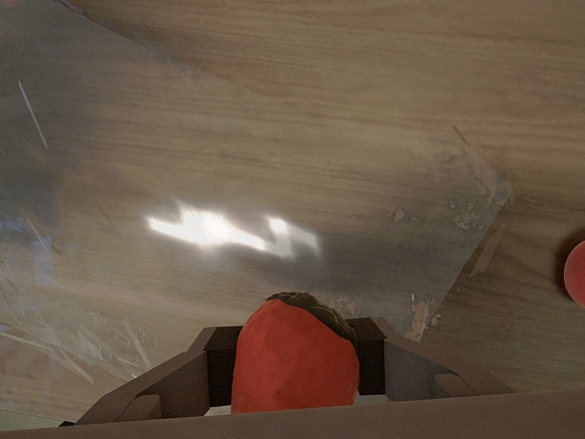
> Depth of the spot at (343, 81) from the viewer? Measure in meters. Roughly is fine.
0.16 m.
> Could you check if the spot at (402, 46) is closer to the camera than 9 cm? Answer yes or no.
No.
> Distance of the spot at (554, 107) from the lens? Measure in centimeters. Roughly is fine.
16 cm.
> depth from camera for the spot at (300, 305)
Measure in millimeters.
69 mm.
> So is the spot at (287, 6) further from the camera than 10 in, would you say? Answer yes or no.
No.
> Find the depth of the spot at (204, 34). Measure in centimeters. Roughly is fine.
17 cm.
